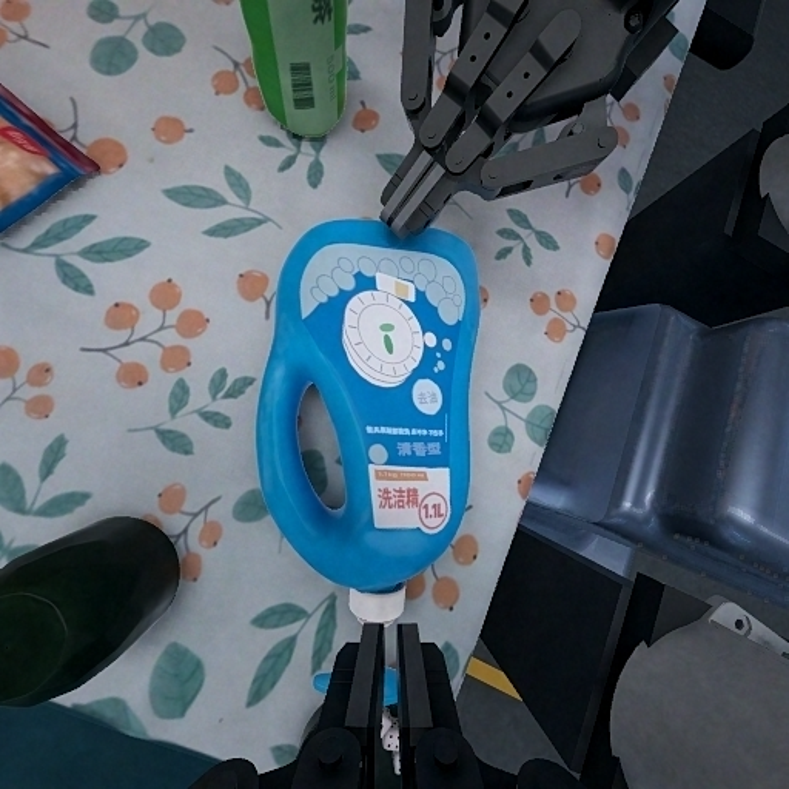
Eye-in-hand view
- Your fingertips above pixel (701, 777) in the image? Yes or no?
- Yes.
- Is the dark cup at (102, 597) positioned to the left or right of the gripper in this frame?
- Left.
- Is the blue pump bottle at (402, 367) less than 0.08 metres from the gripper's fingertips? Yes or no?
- No.
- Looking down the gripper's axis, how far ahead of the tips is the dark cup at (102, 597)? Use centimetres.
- Roughly 6.1 centimetres.
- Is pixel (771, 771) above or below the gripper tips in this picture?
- Below.
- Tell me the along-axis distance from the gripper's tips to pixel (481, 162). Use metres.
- Roughly 0.054 metres.
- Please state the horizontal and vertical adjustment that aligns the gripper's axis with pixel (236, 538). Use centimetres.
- Left by 10.8 centimetres and down by 1.1 centimetres.
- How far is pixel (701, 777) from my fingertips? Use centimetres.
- Roughly 24.2 centimetres.
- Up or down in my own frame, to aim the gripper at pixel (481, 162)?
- Up.
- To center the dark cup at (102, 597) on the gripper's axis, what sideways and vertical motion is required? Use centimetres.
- Left by 14.3 centimetres and down by 1.3 centimetres.
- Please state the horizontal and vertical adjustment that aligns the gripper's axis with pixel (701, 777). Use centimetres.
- Right by 17.9 centimetres and down by 13.4 centimetres.
